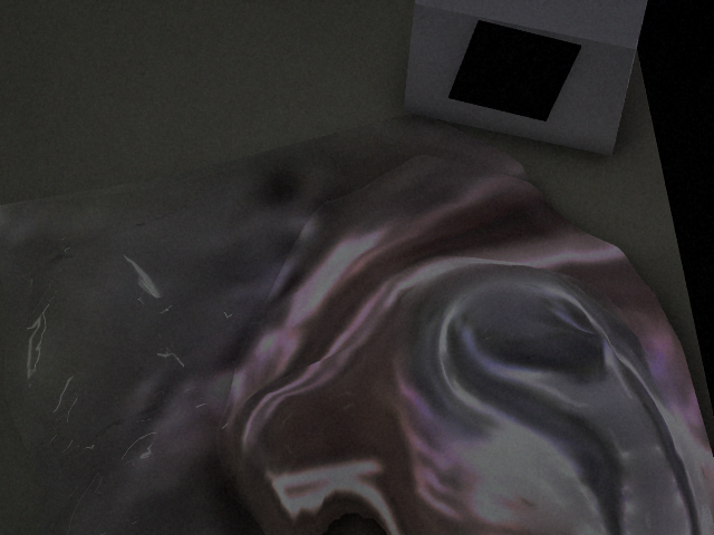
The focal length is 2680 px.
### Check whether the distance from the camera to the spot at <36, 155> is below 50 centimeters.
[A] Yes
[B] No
B

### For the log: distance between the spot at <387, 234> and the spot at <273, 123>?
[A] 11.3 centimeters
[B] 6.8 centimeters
B

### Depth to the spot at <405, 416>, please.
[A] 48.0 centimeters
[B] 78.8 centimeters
B

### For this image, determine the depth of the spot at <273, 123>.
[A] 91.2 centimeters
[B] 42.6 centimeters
A

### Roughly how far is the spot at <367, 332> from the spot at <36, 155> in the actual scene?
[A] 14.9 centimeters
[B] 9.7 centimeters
A

